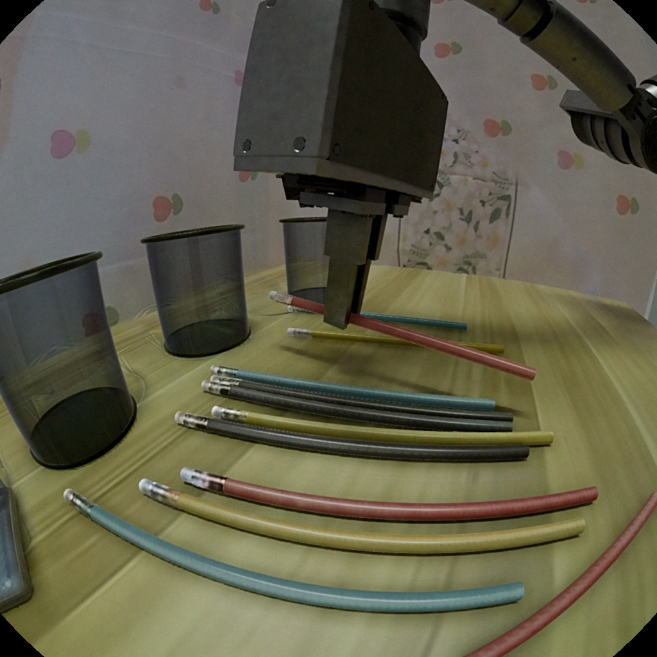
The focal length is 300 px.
**What's the depth to the blue pencil @ column 437, row 598?
(1) 1.4cm
(2) 5.9cm
(3) 2.3cm
(4) 3.7cm**
(2)

**What's the depth to pixel column 212, row 519?
(1) 9.3cm
(2) 5.0cm**
(1)

**What's the depth to the yellow pencil @ column 291, row 528?
(1) 14.2cm
(2) 8.8cm
(3) 5.5cm
(4) 23.0cm**
(2)

**What's the depth to the red pencil @ column 437, row 345?
(1) 6.7cm
(2) 24.5cm
(3) 15.9cm
(4) 10.3cm**
(3)

